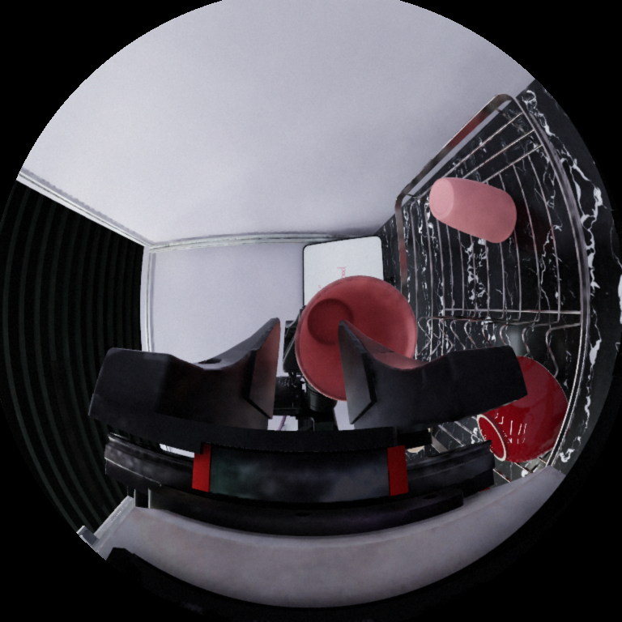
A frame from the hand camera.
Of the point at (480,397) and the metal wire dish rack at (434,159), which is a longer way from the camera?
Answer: metal wire dish rack at (434,159)
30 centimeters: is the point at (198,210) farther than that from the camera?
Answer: yes
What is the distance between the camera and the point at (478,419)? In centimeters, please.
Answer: 16.7
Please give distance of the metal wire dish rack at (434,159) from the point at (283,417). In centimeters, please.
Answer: 50.2
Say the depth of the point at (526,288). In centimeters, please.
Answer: 19.7
